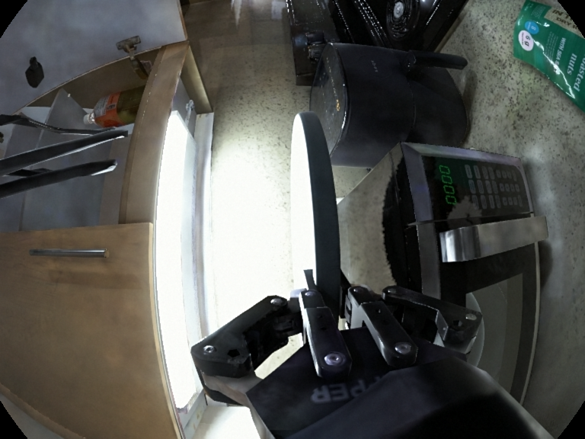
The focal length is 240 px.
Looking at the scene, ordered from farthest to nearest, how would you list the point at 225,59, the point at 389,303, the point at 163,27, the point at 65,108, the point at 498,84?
1. the point at 225,59
2. the point at 65,108
3. the point at 163,27
4. the point at 498,84
5. the point at 389,303

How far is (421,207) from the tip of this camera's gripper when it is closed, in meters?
0.129

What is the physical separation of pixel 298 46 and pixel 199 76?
30.9cm

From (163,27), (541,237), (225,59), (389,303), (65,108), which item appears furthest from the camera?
(225,59)

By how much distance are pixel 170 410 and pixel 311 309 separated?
315 mm

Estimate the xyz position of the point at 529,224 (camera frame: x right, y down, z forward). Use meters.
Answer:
(0.277, 0.006, 0.177)

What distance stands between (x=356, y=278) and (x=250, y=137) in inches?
18.36

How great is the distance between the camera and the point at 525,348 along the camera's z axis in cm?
18.7

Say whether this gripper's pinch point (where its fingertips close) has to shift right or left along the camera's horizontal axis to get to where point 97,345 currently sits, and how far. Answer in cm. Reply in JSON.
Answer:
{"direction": "left", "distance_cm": 31.0}

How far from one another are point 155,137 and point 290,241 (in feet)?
1.260

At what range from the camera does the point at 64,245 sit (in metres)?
0.255

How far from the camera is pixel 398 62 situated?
1.222ft

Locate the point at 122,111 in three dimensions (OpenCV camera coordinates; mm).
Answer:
(-415, -263, 432)

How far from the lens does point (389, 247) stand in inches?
10.59

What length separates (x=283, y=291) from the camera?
1.818ft

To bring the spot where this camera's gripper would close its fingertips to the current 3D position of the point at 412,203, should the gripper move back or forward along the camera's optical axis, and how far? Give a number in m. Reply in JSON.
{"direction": "forward", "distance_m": 0.047}

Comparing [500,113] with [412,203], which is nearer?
[412,203]

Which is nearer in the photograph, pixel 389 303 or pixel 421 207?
pixel 389 303

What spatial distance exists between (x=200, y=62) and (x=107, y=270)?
767 millimetres

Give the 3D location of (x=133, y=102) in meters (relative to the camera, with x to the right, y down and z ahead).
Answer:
(-0.379, -0.279, 0.429)

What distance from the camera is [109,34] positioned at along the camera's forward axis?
27.8 cm

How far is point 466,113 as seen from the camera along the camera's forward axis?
366mm

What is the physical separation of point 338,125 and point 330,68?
135mm

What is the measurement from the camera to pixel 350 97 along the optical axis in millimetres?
353

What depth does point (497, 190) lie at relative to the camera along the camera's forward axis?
223mm

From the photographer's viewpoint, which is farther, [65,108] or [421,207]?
[65,108]

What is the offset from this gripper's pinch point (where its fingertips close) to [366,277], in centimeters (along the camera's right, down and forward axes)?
(9.2, 4.4, 17.2)
